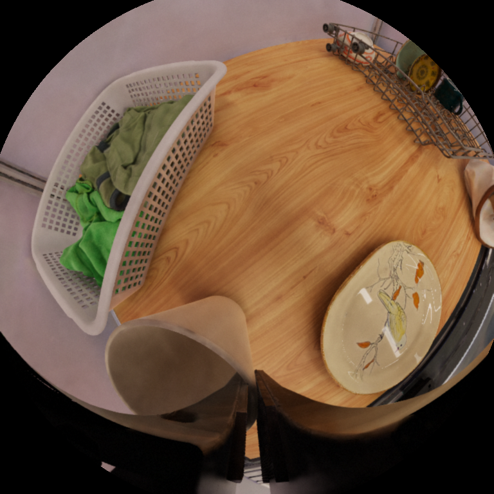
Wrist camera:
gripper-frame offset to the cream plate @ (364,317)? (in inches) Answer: right 5.5 / down 1.5 / forward 3.2
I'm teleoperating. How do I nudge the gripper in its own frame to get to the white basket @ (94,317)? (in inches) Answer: left 6.4 / down 0.6 / forward 1.6
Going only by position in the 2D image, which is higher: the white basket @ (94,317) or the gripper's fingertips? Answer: the white basket @ (94,317)
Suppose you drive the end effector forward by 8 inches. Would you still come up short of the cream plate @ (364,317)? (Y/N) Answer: N
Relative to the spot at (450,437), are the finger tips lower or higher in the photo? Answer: higher
